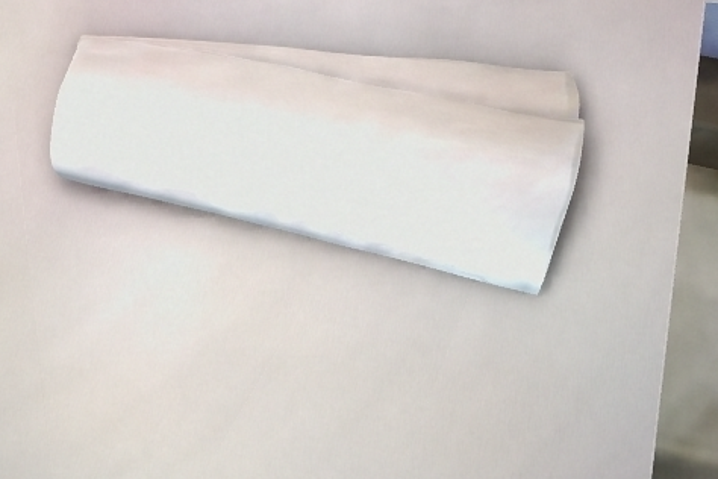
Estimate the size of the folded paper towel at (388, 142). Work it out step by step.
Actual span ≈ 23.8 cm
Endpoints: (69, 64), (573, 188)
Apparent span = √((573 − 69)² + (188 − 64)²) = 519 px
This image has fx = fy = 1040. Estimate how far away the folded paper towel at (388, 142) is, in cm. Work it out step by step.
Depth = focal length × actual span / apparent span = 1040 × 23.8 / 519 = 47.7 cm
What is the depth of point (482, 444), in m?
0.446
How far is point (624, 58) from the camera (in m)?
0.497
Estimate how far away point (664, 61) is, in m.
0.496
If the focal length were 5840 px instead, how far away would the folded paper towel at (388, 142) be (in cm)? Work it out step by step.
Depth = focal length × actual span / apparent span = 5840 × 23.8 / 519 = 267.8 cm
